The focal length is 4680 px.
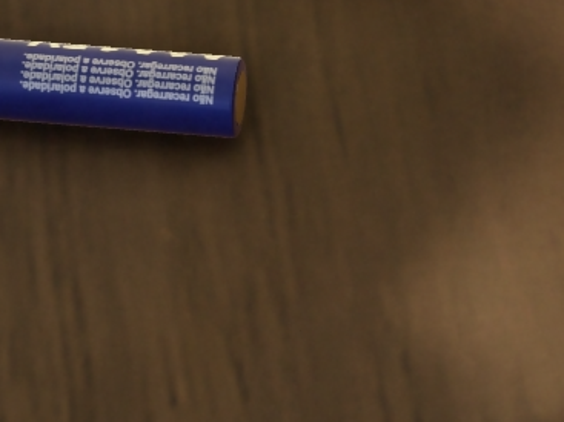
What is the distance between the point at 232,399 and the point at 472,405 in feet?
0.094

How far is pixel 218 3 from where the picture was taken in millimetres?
615

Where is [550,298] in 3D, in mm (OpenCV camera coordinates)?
(33, 11, 572)

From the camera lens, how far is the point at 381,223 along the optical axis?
0.583 m

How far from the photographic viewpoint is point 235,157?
0.593 meters

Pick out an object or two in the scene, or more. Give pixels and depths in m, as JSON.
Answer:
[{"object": "blue battery", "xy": [142, 75], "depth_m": 0.590}]

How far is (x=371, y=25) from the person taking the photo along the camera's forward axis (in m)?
0.611

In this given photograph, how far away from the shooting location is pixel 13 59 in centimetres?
59.3

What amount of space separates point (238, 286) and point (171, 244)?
12mm

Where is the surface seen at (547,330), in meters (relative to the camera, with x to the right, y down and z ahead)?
(0.032, 0.014, 0.568)

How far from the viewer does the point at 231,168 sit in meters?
0.592

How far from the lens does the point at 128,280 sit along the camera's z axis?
1.894ft

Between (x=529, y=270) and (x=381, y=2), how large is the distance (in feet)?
0.180

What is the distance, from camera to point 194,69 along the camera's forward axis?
59.0 centimetres
